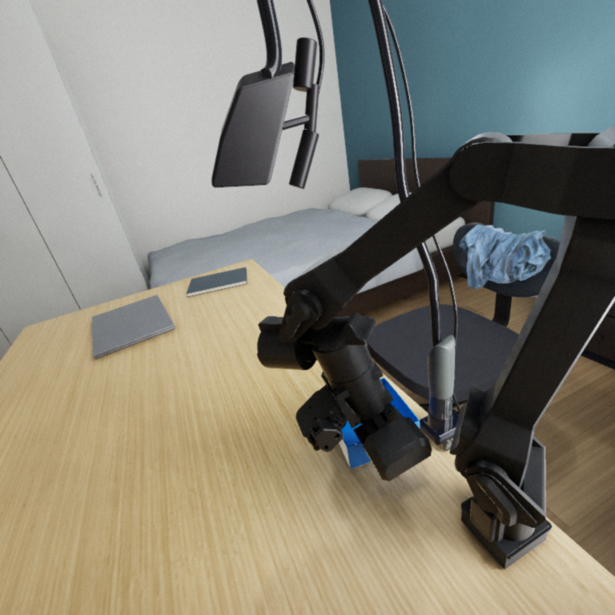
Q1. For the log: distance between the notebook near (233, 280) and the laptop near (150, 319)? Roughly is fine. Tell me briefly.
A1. Just about 31 centimetres.

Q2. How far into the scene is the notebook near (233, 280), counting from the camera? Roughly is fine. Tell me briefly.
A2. Looks like 122 centimetres.

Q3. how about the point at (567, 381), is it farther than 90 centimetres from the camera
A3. yes

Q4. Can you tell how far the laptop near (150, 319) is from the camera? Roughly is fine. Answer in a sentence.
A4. That's 105 centimetres.

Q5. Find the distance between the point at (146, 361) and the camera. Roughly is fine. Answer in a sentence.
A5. It's 86 centimetres away.

